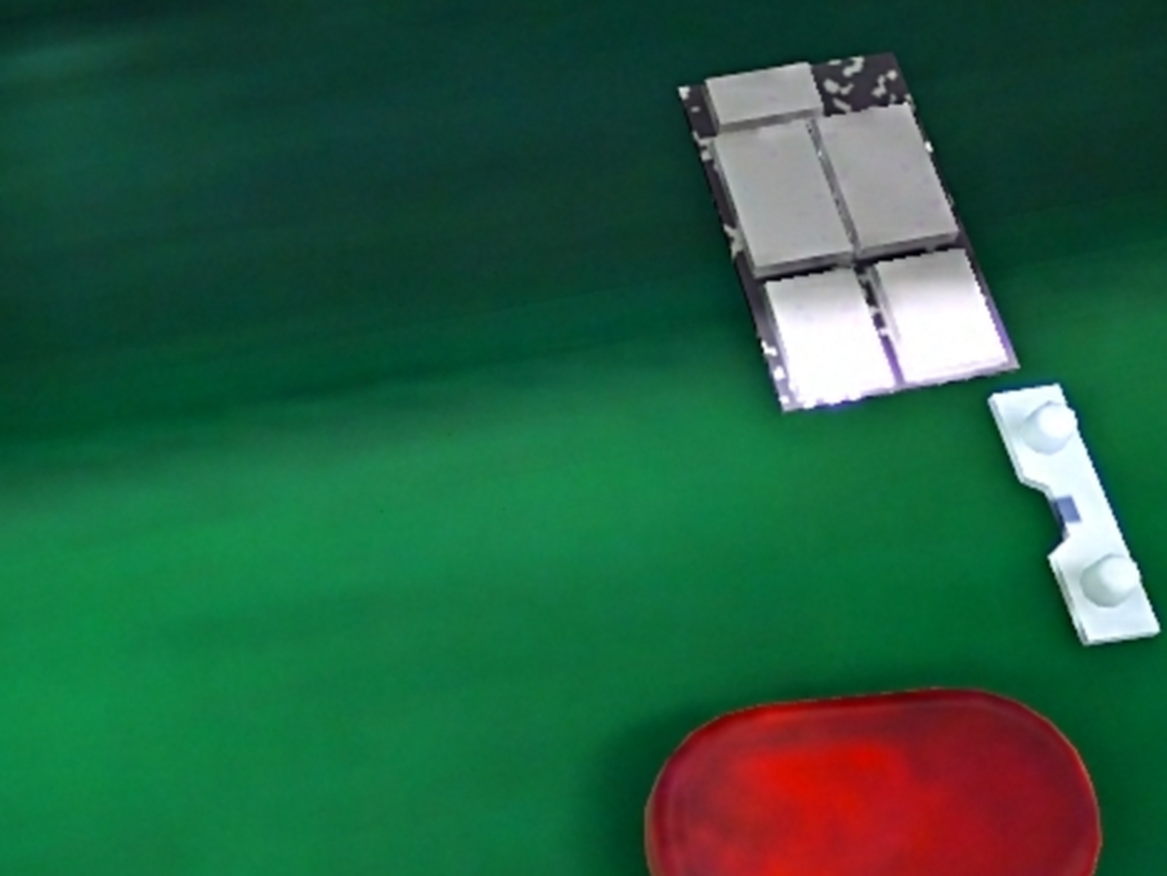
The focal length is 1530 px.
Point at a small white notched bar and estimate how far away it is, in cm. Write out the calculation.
Pixel: (1125, 613)
Edges: (1025, 390), (1122, 639)
Apparent span = √((1122 − 1025)² + (639 − 390)²) = 267 px
Physical span ≈ 4.1 cm
Depth = focal length × physical span / apparent span = 1530 × 4.1 / 267 = 23.5 cm
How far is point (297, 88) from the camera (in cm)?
26.6
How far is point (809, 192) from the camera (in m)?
0.25
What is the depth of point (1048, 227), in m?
0.25
